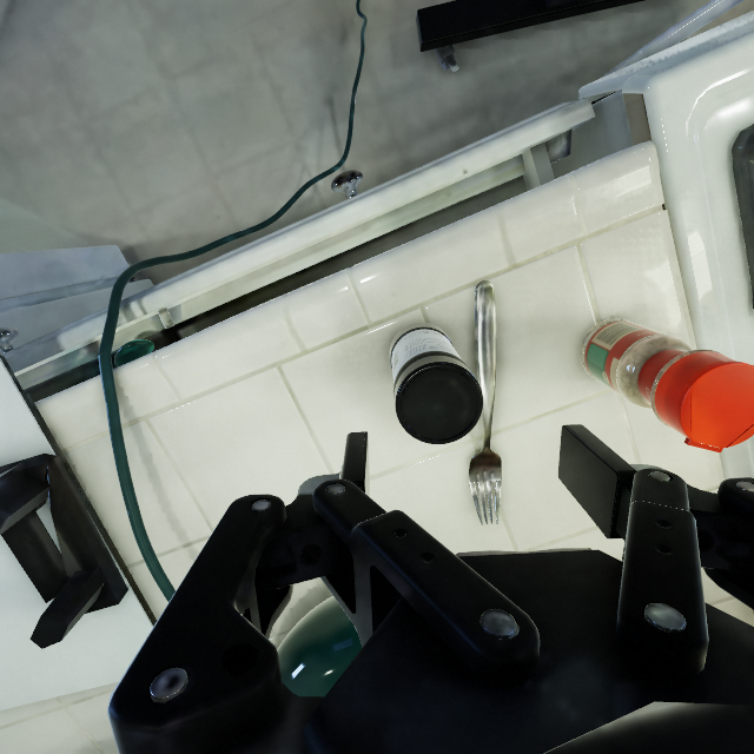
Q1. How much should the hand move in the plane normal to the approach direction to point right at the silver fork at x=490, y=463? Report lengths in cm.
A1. right: 5.7, then down: 9.1

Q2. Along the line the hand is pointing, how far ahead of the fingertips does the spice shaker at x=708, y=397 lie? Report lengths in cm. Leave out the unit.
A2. 4.5

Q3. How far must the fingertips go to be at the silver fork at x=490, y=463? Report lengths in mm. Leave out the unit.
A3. 192

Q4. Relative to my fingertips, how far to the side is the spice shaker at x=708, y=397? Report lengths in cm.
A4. right: 12.5

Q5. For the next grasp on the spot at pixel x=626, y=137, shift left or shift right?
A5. right

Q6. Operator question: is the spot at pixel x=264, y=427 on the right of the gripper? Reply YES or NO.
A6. NO

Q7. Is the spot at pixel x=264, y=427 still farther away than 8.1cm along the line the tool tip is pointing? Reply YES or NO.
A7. YES

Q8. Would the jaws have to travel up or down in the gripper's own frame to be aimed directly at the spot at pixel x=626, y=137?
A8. up

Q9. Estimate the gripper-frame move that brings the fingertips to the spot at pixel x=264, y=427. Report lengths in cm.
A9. left: 11.4, then down: 6.3, then forward: 16.4

